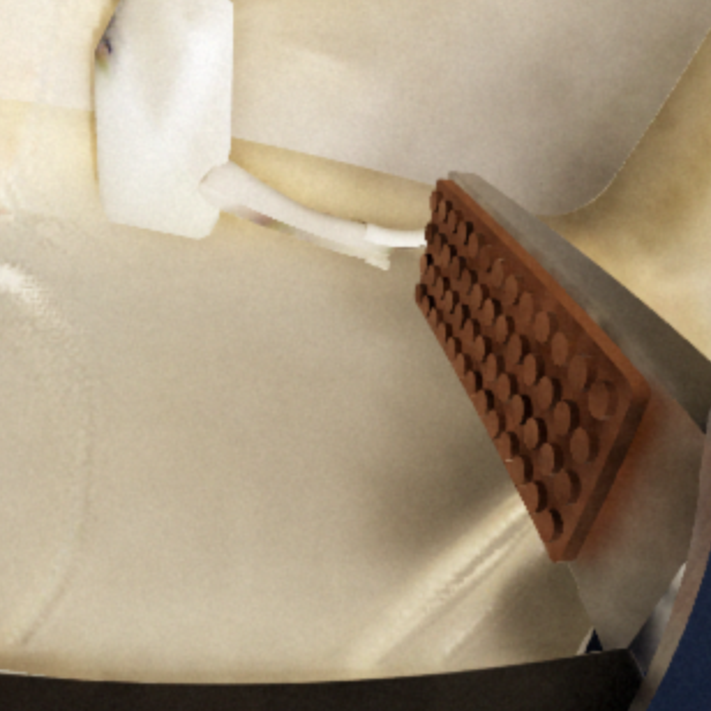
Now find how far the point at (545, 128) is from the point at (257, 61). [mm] 103 mm.
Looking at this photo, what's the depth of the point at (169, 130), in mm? 193 mm.
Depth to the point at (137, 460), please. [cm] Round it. 19 cm.
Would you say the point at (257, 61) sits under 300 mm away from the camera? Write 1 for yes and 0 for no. 1
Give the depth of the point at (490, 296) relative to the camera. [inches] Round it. 3 in.
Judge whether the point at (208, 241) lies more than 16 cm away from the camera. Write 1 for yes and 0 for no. 1
